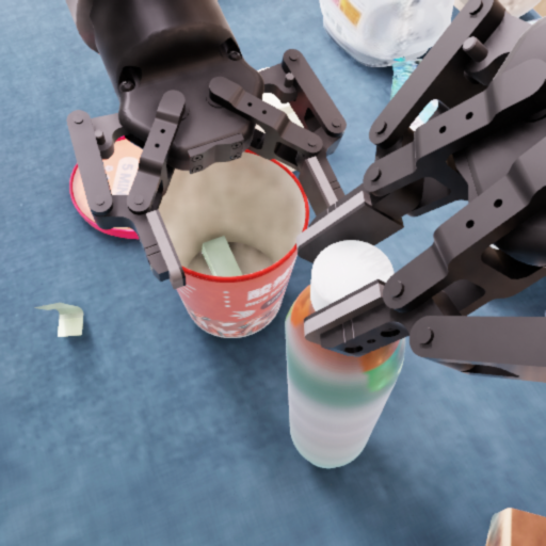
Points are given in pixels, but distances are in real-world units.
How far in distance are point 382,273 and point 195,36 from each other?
0.174 meters

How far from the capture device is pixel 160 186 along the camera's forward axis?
0.307 metres

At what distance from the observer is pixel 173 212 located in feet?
1.393

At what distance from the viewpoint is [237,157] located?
1.061ft

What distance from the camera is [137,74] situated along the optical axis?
0.309 m

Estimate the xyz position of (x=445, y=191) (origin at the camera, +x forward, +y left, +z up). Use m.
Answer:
(0.196, -0.060, 0.028)

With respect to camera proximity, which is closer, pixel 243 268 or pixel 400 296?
pixel 400 296

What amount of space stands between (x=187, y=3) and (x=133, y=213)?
0.375 ft

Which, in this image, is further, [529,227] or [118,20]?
[118,20]

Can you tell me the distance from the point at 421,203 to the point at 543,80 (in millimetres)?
63

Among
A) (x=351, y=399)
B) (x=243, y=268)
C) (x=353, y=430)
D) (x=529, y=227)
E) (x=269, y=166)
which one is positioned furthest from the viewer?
(x=243, y=268)

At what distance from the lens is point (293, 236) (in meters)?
0.420

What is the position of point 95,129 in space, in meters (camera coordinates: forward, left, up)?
(0.304, 0.095, 0.077)

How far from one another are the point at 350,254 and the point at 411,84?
63 millimetres

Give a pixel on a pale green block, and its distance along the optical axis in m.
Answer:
(215, 250), 0.470 m

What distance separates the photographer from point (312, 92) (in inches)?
12.58

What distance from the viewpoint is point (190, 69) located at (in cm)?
31.4

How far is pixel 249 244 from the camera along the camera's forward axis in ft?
1.601
